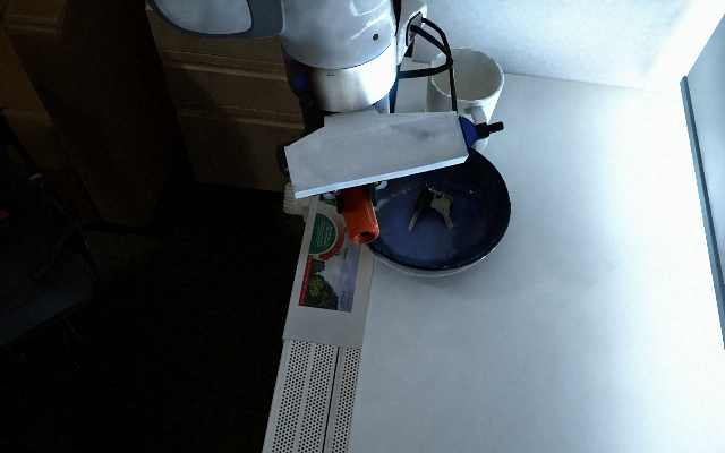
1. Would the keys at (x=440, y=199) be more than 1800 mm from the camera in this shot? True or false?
False.
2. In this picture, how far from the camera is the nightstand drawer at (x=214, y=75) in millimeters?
1359
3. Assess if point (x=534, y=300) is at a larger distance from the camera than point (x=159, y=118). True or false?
False.
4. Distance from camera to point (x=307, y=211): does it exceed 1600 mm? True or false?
False.
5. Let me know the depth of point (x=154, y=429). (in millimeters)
1450
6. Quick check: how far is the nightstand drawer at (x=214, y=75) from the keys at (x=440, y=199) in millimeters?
721
